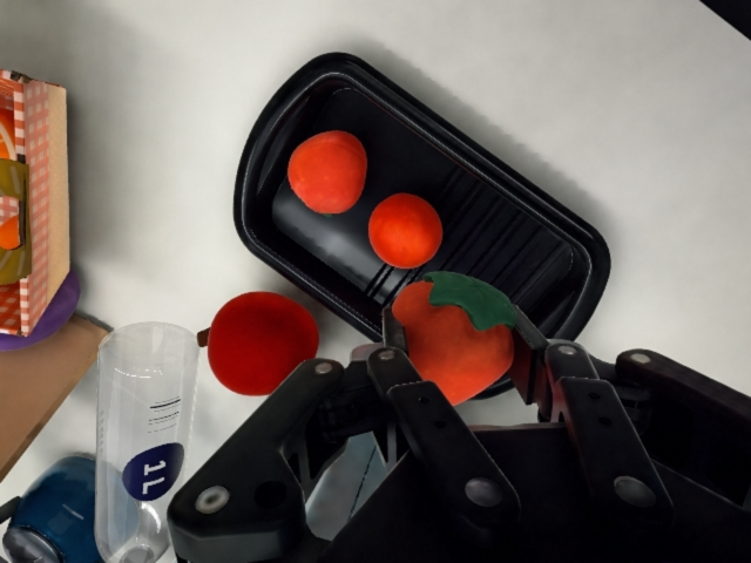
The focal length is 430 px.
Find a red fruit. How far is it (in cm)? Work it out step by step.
Position in the image: (244, 358)
Endpoints: (214, 375), (301, 304)
Span in the image = sqrt((301 - 214)**2 + (375 - 304)**2) = 112 px
Actual span ~ 7.8 cm
Distance from the camera = focal length * actual span / span in the image = 430 * 7.8 / 112 = 29.9 cm
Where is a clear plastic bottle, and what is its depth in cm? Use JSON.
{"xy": [163, 354], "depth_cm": 34.4}
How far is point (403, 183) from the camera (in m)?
0.303
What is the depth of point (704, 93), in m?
0.249
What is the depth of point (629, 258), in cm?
28.6
